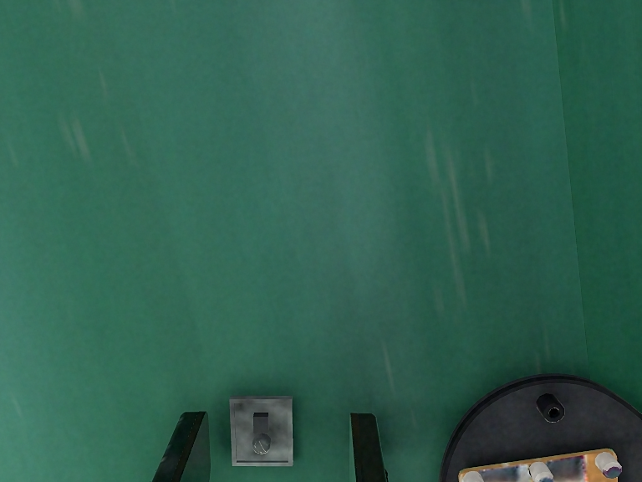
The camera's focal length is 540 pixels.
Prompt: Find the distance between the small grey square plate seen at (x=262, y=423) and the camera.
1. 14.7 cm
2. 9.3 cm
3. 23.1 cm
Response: 1.

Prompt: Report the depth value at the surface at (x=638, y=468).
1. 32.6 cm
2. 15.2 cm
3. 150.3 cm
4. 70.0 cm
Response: 2.

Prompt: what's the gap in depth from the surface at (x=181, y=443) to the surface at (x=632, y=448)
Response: 2.3 cm

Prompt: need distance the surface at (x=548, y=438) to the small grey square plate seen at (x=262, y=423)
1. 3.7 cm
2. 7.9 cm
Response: 2.

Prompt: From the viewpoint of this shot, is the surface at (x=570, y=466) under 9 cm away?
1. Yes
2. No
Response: 2.

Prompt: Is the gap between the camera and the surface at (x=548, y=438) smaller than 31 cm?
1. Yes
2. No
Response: 1.

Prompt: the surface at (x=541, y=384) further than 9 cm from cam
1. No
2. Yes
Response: 2.

